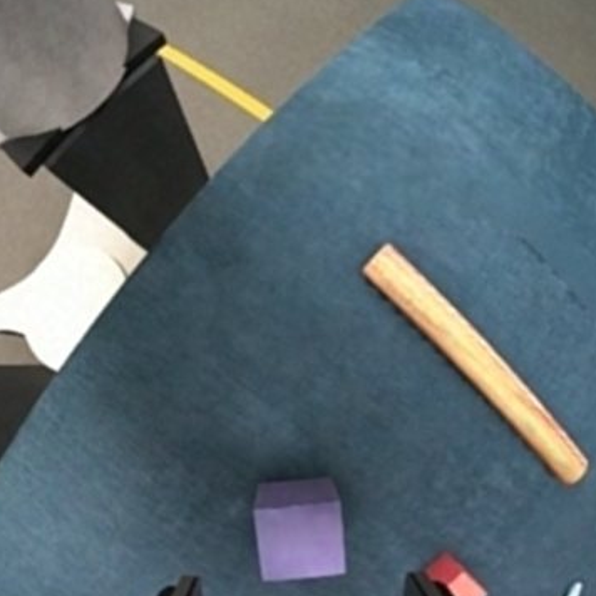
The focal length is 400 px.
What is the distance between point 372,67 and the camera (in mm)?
305

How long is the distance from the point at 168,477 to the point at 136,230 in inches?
13.51

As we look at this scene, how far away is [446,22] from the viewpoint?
1.045ft

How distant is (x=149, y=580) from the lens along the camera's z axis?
24.0 cm

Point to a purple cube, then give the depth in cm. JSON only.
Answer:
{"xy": [315, 551], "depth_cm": 20.3}

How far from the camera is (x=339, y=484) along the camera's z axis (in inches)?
10.12

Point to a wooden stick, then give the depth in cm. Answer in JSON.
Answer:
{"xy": [518, 395], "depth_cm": 24.4}

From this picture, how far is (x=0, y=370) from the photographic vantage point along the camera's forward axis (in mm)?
599

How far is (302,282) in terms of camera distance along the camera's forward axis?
0.905 feet

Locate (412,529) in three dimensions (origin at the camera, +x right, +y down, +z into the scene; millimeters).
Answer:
(85, 168, 253)

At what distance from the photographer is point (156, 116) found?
36.2 centimetres

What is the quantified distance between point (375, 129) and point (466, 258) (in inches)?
4.77

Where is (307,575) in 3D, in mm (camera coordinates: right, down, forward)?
(7, 164, 201)

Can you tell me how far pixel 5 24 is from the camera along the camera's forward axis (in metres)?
0.169

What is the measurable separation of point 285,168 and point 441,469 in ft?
0.810

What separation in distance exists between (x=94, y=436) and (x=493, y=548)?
1.045 ft

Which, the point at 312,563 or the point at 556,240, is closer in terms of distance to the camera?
the point at 312,563

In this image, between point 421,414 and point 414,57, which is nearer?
point 421,414

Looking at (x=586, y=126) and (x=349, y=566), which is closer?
(x=349, y=566)
